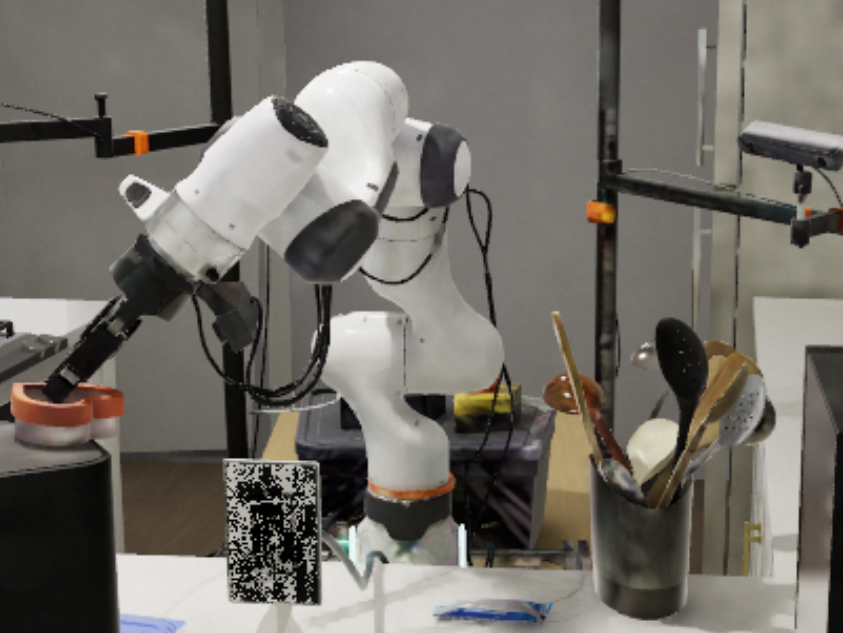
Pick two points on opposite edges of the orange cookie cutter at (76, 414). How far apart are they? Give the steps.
Actual size: about 9.6 cm
Opposite edges: (13, 414), (121, 414)
Size in pixels = 121 - 13 = 108 px
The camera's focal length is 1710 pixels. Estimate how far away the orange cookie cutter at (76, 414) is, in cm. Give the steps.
Depth = focal length * actual size / size in pixels = 1710 * 9.6 / 108 = 152.0 cm
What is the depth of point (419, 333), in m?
2.25
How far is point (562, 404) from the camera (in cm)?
203.4
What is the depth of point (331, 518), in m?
2.49
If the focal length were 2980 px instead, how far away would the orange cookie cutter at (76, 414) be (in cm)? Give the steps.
Depth = focal length * actual size / size in pixels = 2980 * 9.6 / 108 = 264.9 cm
